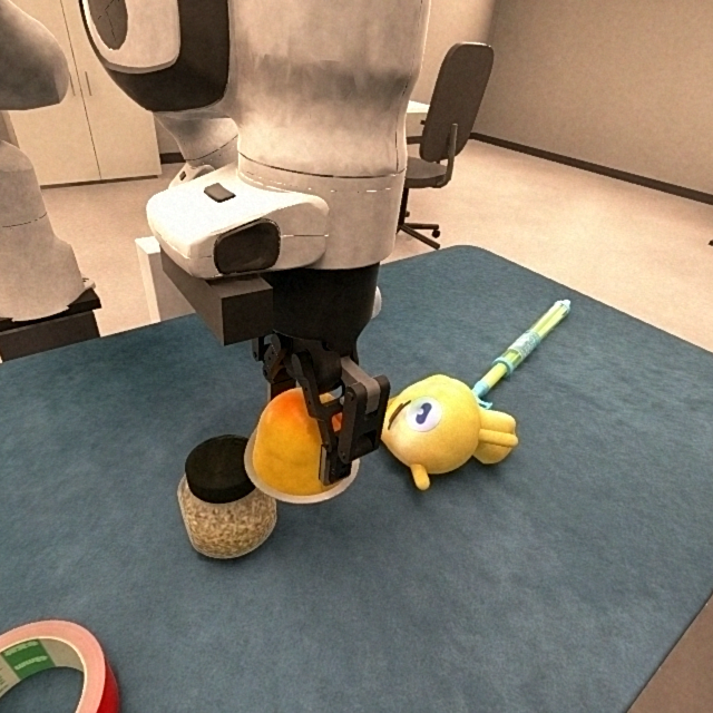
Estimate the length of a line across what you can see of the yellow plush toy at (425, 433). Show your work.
Physical size ≈ 12.5 cm
Endpoints: (388, 448), (488, 410)
Size in the image = √((488 - 388)² + (448 - 410)²) = 107 px
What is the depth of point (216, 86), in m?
0.21
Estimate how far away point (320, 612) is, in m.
0.41
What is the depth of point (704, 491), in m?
0.56
